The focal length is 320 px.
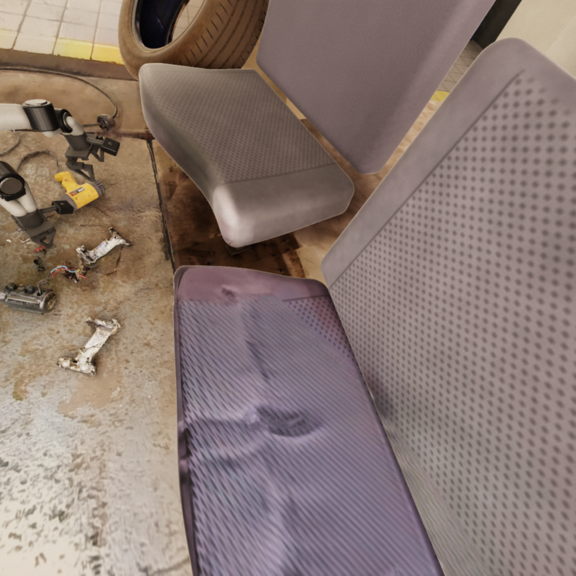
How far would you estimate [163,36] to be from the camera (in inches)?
61.25

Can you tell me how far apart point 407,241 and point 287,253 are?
636 mm

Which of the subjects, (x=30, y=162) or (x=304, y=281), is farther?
(x=30, y=162)

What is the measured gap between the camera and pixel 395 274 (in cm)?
59.0

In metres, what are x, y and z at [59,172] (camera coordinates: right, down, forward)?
(-0.820, -0.415, 1.150)

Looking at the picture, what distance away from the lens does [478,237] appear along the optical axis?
45.1cm

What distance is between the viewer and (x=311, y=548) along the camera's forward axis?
0.529 metres

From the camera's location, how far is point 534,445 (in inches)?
15.62

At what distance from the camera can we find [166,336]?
3.082 feet

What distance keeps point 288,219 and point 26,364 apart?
0.778 metres

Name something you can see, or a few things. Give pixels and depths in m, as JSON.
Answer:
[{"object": "yellow heat gun", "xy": [76, 201], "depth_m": 1.062}, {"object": "car bench seat", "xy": [243, 115], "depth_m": 1.016}, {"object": "silver housing", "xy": [93, 256], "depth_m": 0.998}, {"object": "dark grey cable", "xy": [0, 68], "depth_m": 1.347}]

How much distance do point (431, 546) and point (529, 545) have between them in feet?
0.746

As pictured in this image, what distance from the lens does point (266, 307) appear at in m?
0.745

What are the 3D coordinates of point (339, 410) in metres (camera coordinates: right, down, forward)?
(0.106, 0.252, 0.661)

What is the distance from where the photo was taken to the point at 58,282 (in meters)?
0.951

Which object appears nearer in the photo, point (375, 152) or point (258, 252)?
point (375, 152)

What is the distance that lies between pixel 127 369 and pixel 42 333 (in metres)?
0.249

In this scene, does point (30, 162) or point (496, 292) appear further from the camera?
point (30, 162)
